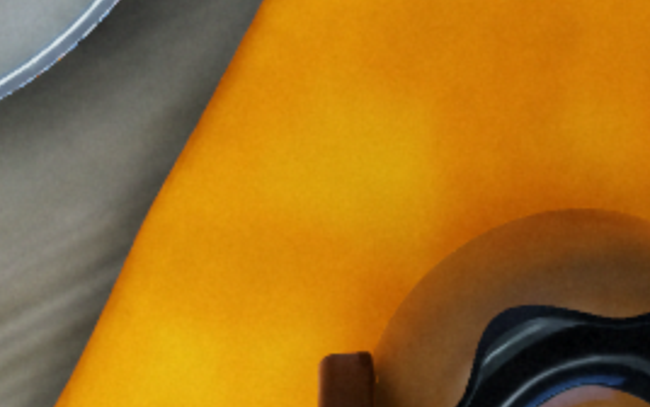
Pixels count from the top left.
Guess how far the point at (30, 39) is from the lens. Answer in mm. 170 millimeters
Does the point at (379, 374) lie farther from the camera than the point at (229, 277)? no
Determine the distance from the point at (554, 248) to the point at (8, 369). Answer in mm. 114 millimeters
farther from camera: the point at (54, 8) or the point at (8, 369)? the point at (8, 369)
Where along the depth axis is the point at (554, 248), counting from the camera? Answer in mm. 144 millimeters
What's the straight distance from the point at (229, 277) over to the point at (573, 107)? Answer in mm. 63 millimeters
